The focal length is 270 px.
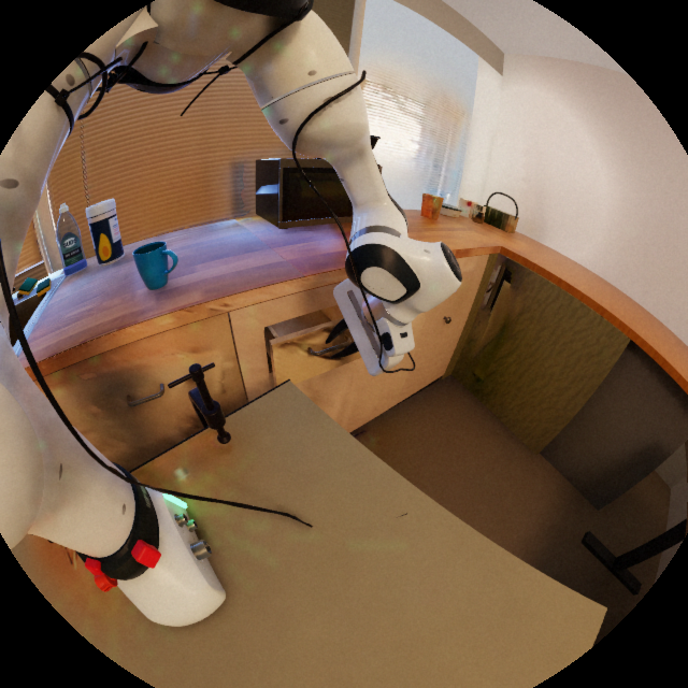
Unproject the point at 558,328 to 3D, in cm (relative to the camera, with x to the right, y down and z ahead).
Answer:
(95.3, -6.9, 93.7)

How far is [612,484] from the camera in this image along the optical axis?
0.76 meters

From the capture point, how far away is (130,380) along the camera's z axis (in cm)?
44.0

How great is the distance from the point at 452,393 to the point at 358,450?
128.3 cm

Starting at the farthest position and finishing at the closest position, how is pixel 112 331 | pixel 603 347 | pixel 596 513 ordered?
pixel 596 513 > pixel 603 347 > pixel 112 331

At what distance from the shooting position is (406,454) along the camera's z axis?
1.19m

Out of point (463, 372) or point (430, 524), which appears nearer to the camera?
point (430, 524)

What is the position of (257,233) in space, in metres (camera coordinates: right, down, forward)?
(-0.286, -0.365, 0.813)

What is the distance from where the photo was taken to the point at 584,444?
91.8 centimetres

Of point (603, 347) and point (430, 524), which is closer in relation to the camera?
point (430, 524)

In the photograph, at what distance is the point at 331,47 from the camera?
0.467ft

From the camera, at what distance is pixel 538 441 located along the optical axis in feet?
3.69

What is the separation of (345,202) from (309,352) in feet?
2.02

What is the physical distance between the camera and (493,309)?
122.8cm

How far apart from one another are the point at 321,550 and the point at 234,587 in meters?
0.12

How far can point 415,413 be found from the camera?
1.38 meters

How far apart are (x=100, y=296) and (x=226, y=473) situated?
53.3cm
